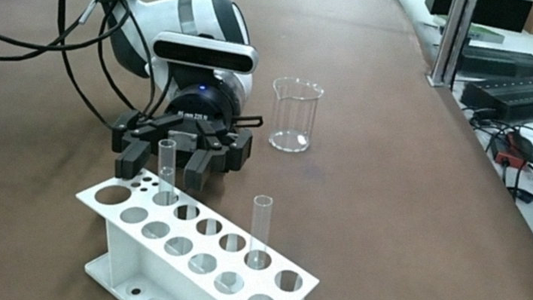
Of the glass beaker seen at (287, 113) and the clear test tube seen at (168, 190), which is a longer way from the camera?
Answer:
That would be the glass beaker.
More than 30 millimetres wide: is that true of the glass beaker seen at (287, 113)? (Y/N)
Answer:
Y
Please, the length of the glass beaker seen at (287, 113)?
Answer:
Probably 118 millimetres.
